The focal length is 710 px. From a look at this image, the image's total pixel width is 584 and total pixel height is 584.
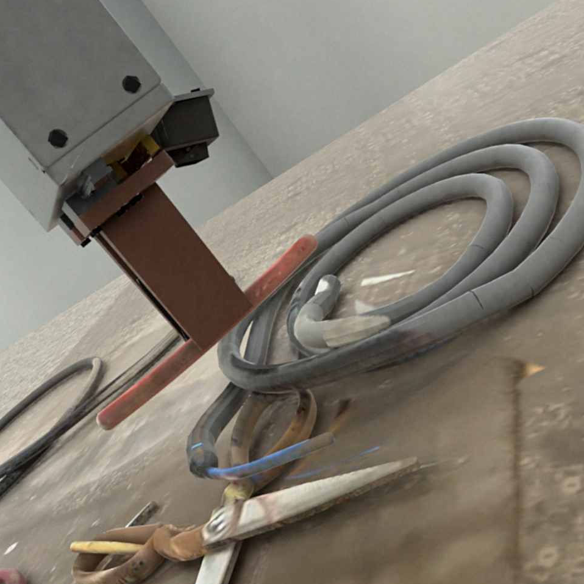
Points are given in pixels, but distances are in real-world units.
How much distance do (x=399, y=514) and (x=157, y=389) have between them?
10.4 cm

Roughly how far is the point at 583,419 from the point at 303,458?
0.417 ft

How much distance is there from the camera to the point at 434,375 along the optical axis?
29.9 cm

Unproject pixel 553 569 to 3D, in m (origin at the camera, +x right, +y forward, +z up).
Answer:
(0.068, 0.187, -0.073)

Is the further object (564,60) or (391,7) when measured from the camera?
(391,7)

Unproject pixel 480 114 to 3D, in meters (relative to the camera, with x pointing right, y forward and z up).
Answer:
(0.149, 0.567, 0.140)

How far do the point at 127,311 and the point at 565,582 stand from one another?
69.5cm

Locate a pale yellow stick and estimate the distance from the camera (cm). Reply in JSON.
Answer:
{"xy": [123, 547], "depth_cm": 32.5}

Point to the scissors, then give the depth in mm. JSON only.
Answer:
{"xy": [244, 515], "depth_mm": 282}

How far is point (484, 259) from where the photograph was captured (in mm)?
340

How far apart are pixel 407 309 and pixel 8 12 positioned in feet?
0.672

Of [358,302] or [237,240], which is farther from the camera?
[237,240]

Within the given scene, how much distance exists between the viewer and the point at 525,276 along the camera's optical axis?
0.963ft

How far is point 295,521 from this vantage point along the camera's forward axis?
0.265 meters

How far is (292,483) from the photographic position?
301 mm

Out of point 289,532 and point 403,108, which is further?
point 403,108

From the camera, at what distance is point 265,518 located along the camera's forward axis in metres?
0.273

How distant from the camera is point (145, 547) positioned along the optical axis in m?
0.310

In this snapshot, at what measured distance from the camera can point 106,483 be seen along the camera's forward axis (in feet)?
1.422
